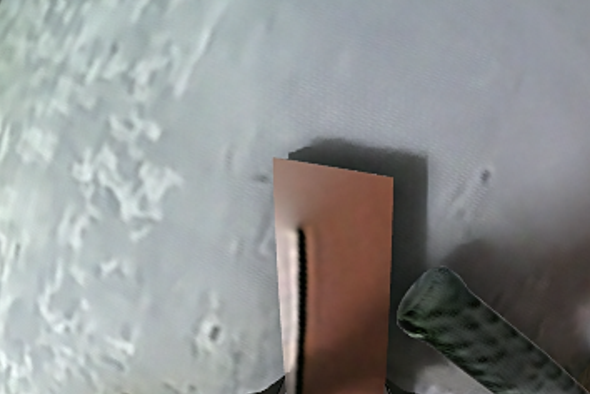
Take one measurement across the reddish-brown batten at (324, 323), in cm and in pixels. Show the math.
True size ≈ 4.3 cm
Edges: (280, 323), (388, 323)
Apparent size = 388 - 280 = 108 px
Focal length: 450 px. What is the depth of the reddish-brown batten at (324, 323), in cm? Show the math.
Distance = focal length × true size / apparent size = 450 × 4.3 / 108 = 17.9 cm
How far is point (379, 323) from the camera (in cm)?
17.5
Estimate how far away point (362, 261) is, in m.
0.173
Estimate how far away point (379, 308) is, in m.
0.174
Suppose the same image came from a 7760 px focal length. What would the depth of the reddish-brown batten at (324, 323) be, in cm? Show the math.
Distance = focal length × true size / apparent size = 7760 × 4.3 / 108 = 309.0 cm
